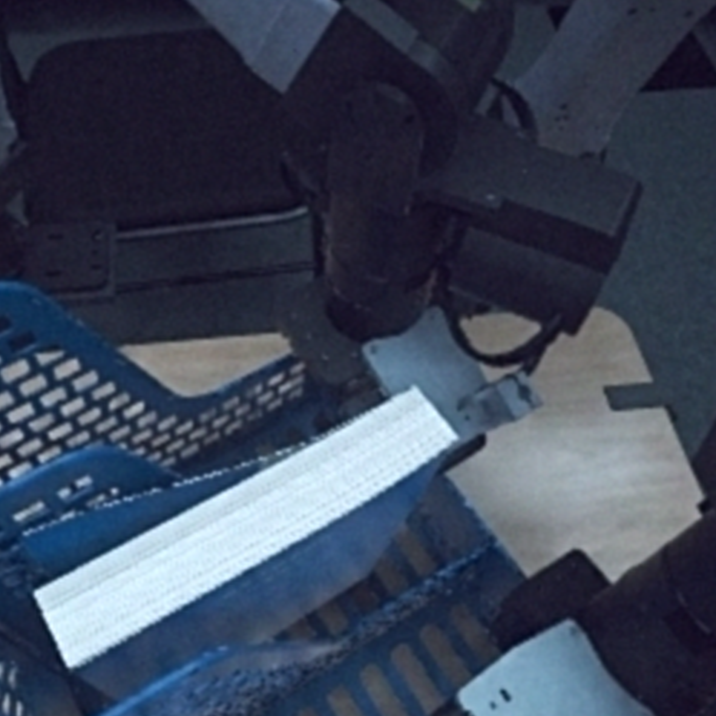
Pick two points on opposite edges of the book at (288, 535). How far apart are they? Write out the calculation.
Actual size ≈ 16.9 cm
Opposite edges: (49, 625), (428, 483)
Size in pixels = √((428 − 49)² + (625 − 483)²) = 405 px
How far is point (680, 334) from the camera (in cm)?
129.9
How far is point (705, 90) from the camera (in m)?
1.634
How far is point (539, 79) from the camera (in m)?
0.490
